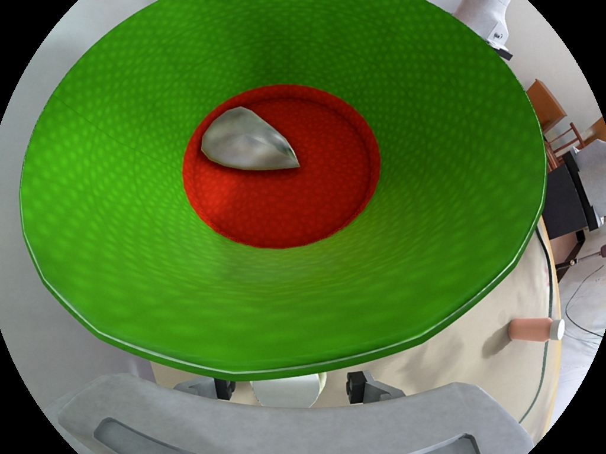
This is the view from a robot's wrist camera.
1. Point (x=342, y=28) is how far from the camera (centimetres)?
18.8
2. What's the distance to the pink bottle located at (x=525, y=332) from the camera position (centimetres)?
16.4
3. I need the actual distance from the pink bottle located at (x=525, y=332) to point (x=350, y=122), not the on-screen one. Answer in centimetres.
39.1
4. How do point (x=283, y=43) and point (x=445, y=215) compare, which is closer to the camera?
point (x=445, y=215)
